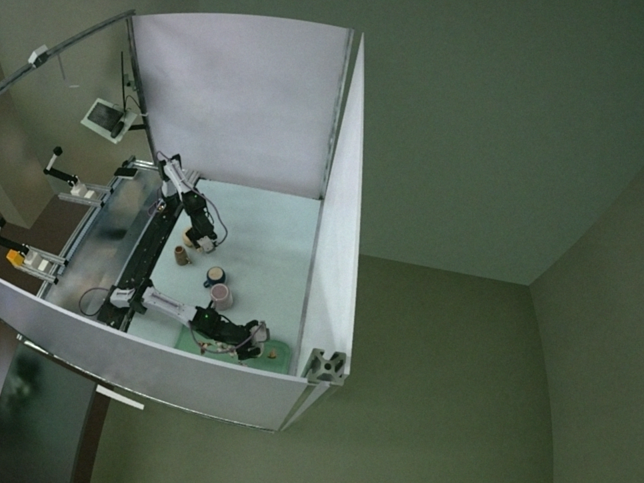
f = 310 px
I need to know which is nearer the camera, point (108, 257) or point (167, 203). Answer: point (108, 257)
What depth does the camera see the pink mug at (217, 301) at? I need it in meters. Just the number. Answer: 1.154
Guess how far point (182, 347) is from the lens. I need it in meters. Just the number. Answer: 1.081
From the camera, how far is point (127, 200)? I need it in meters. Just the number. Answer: 1.481
